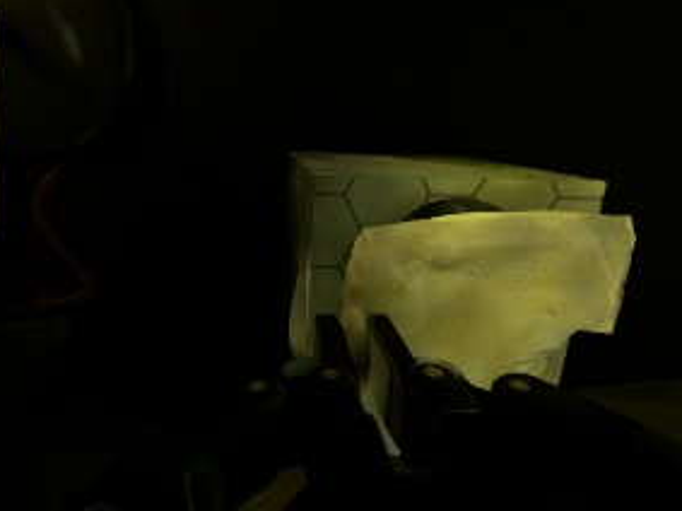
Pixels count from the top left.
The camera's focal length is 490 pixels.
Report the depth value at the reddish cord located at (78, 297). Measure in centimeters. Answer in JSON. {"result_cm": 29.6}
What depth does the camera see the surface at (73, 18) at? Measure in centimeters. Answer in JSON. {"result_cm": 23.7}
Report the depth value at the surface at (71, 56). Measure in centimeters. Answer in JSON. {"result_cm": 24.1}
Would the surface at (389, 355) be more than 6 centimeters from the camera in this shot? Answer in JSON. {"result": true}
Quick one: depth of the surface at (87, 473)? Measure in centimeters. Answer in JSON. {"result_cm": 45.6}
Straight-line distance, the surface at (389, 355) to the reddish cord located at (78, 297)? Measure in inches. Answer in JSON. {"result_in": 9.7}
